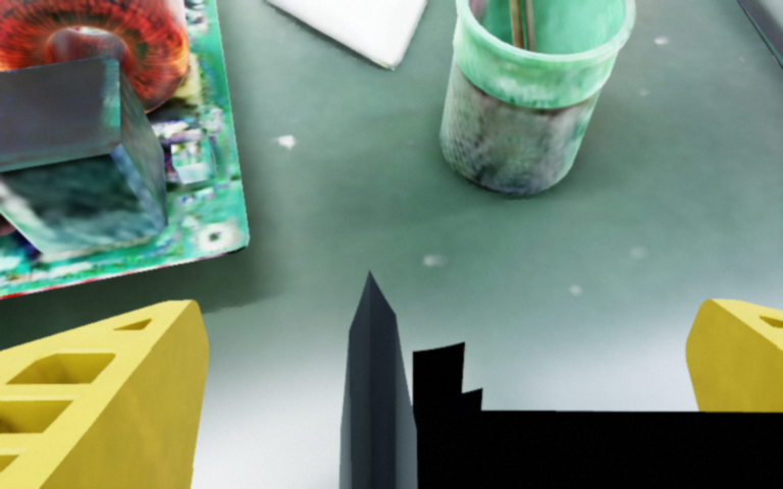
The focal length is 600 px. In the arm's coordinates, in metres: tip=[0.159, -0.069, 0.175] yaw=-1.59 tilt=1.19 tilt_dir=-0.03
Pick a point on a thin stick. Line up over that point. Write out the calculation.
Thin stick: pixel (531, 41)
Where the gripper would land: (420, 436)
Gap right in the image ≈ 0.041 m
Gap up in the image ≈ 0.126 m
Image right, in the arm's axes = (cos(yaw), sin(yaw)) = (cos(-1.59), sin(-1.59)) = (-0.019, -1.000)
Image up, in the arm's axes = (-sin(yaw), cos(yaw)) = (1.000, -0.019)
Move = gap right * image right + gap up * image up = 0.041 * (-0.019, -1.000) + 0.126 * (1.000, -0.019) = (0.125, -0.043) m
New position = tip + move = (0.159, -0.069) + (0.125, -0.043) = (0.284, -0.112) m
Length of the move = sqrt(0.125^2 + (-0.043)^2) = 0.132 m
Lined up already (within 0.02 m)? 0.132 >= 0.02, so no
